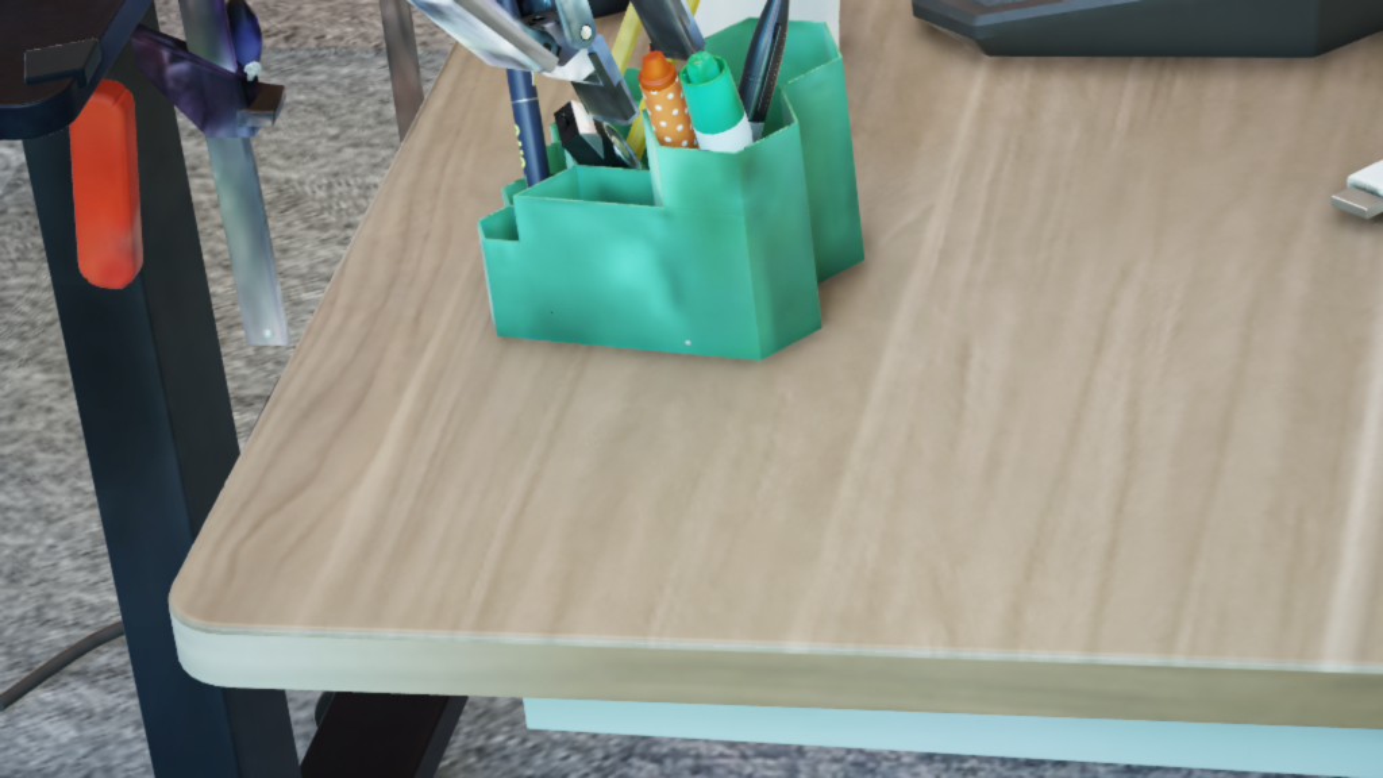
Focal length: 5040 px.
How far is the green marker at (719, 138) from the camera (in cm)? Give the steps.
Actual span ≈ 1.9 cm
Edges: (699, 146), (750, 127)
Span in the image = sqrt((750 - 699)^2 + (146 - 127)^2) = 54 px
Depth = focal length * actual span / span in the image = 5040 * 1.9 / 54 = 177.3 cm
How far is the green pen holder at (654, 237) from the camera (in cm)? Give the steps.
Actual span ≈ 14.1 cm
Edges: (476, 222), (856, 180)
Span in the image = sqrt((856 - 476)^2 + (222 - 180)^2) = 382 px
Depth = focal length * actual span / span in the image = 5040 * 14.1 / 382 = 186.0 cm
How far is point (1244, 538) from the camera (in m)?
1.699
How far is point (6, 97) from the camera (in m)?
2.063
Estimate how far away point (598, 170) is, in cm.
184.3
